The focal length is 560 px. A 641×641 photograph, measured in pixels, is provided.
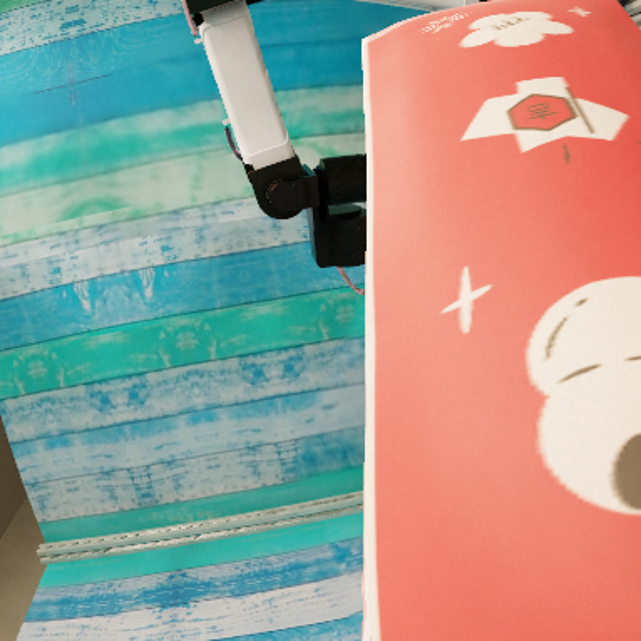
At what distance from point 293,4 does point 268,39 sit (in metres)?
0.075

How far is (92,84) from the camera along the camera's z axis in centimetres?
79.4

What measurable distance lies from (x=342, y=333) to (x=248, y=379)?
0.173 meters

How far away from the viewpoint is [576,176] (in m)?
0.103

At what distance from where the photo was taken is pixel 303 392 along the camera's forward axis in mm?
940

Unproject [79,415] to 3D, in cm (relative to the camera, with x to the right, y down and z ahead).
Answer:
(-41.2, 15.5, 88.7)

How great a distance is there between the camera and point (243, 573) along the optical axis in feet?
2.724

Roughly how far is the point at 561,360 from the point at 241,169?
830 millimetres

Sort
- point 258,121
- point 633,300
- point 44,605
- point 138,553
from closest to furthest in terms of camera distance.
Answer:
point 633,300 → point 258,121 → point 44,605 → point 138,553

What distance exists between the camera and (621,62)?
13.5 centimetres

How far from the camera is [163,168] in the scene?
83.8 cm

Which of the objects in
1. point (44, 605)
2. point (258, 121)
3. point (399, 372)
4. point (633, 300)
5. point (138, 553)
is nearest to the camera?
point (633, 300)

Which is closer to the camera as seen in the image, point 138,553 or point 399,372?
point 399,372

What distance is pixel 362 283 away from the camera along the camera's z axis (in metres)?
0.922

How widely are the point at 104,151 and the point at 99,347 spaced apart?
0.315 meters

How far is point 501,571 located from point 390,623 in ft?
0.075

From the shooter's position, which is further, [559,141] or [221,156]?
[221,156]

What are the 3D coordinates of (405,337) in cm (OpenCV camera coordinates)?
(1.7, 0.3, 11.0)

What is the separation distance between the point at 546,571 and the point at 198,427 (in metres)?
0.902

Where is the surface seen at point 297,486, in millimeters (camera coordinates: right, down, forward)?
(-44, 295, 971)

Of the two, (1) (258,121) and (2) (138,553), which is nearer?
(1) (258,121)

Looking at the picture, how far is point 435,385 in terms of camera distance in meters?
0.096

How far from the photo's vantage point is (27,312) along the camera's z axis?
0.842m
